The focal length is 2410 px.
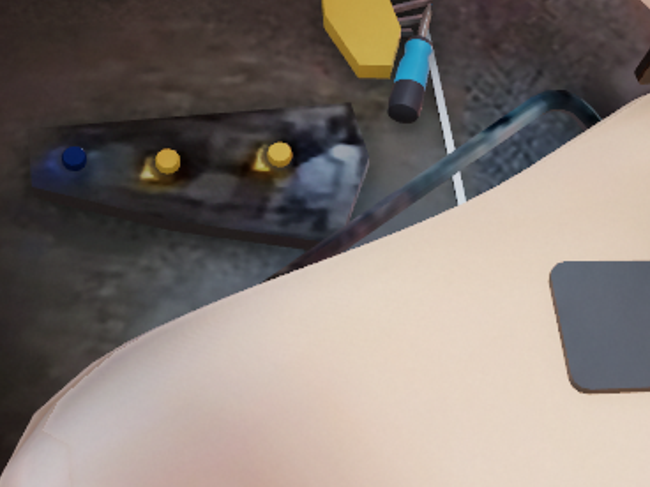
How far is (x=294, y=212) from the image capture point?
1.425 metres

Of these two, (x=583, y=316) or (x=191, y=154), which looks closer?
(x=583, y=316)

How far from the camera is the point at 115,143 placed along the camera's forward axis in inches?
56.55

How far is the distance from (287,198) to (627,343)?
357 mm

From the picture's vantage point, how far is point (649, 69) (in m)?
1.105

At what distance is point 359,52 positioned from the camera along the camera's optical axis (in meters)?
1.489

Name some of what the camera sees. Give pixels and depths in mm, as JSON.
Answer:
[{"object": "short blue screwdriver", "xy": [410, 94], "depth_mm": 1470}, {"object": "dark grey tapered box", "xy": [283, 172], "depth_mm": 1439}, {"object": "long thin rod", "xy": [438, 94], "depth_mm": 1494}]

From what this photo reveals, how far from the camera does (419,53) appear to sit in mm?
1491

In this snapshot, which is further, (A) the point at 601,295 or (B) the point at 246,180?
(B) the point at 246,180

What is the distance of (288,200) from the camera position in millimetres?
1429

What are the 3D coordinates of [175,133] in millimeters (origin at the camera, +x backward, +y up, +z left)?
(-1445, 66, 90)

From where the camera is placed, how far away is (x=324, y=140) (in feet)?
4.771

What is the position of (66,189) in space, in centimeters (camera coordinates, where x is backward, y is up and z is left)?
(-141.6, 3.2, 15.2)

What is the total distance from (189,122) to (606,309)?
401 mm

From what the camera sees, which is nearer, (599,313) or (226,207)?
(599,313)

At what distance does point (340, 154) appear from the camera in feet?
4.758

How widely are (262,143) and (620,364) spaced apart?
39.4 cm

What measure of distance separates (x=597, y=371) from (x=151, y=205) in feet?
1.280
